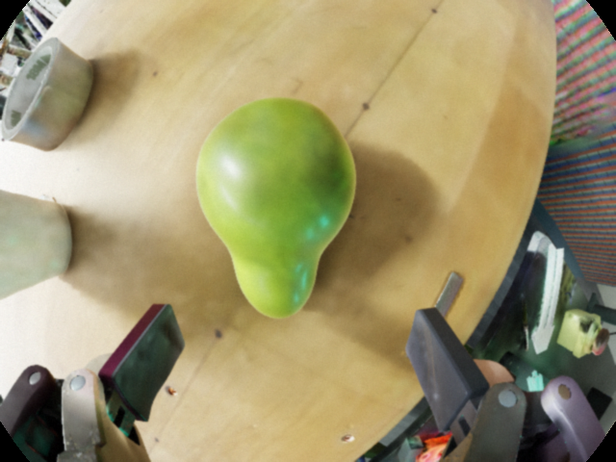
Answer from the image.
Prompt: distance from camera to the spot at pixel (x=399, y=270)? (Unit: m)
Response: 0.133

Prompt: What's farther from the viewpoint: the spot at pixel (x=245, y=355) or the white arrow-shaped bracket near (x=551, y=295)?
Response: white arrow-shaped bracket near (x=551, y=295)

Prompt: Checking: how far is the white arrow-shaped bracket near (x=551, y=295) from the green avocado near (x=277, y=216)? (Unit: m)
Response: 0.402

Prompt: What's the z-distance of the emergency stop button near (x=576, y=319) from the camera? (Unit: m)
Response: 0.203

